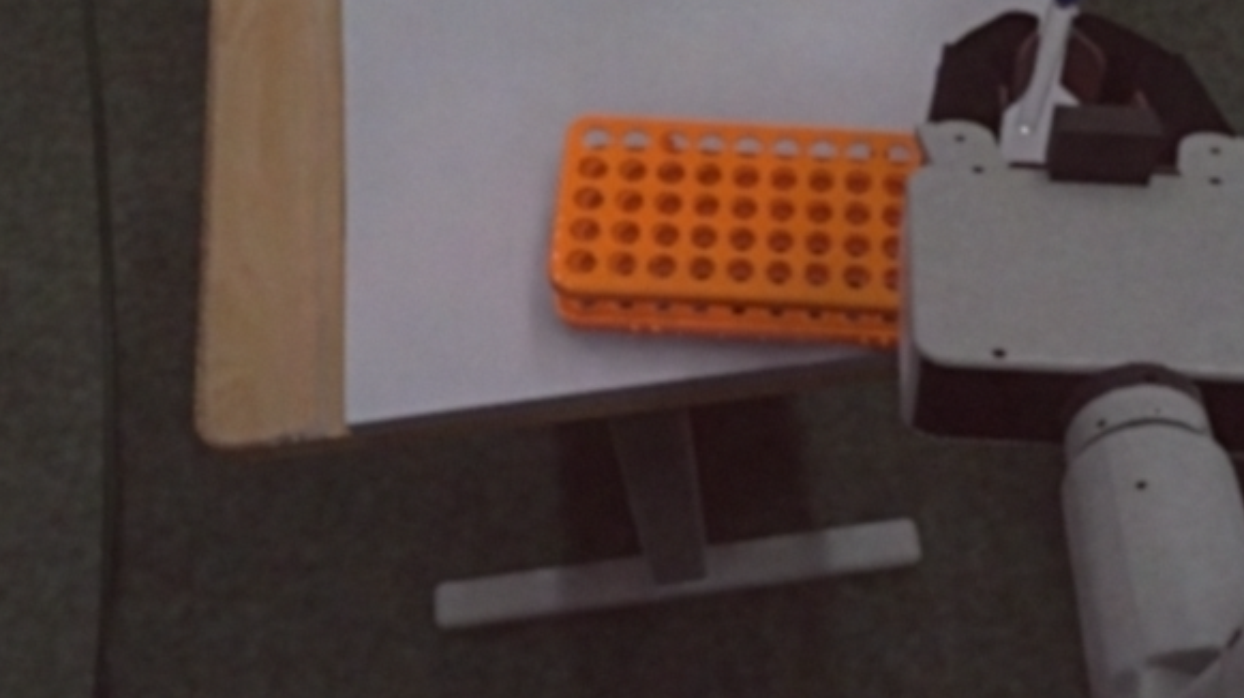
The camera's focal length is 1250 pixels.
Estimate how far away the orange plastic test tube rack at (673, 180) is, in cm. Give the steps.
Physical span: about 13.1 cm
Edges: (727, 338), (739, 124)
Span in the image = sqrt((739 - 727)^2 + (338 - 124)^2) = 214 px
Depth = focal length * physical span / span in the image = 1250 * 13.1 / 214 = 76.5 cm
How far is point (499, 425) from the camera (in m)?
0.75
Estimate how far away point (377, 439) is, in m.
0.74
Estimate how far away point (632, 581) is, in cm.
126.8
